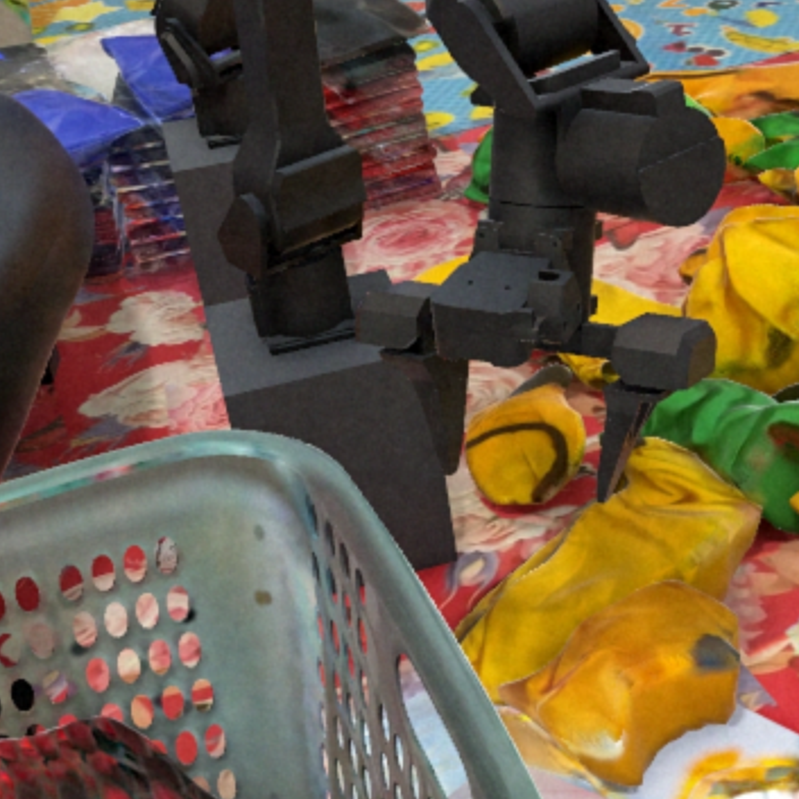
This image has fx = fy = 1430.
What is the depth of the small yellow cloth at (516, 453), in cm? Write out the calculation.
Physical size ≈ 10.2 cm
Edges: (475, 482), (577, 412)
Size in pixels = √((577 − 475)² + (482 − 412)²) = 124 px
Distance from the camera = focal length × physical size / size in pixels = 1430 × 10.2 / 124 = 117.6 cm
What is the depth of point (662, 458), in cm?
108.7
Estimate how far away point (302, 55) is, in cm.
90.5
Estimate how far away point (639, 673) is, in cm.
87.7
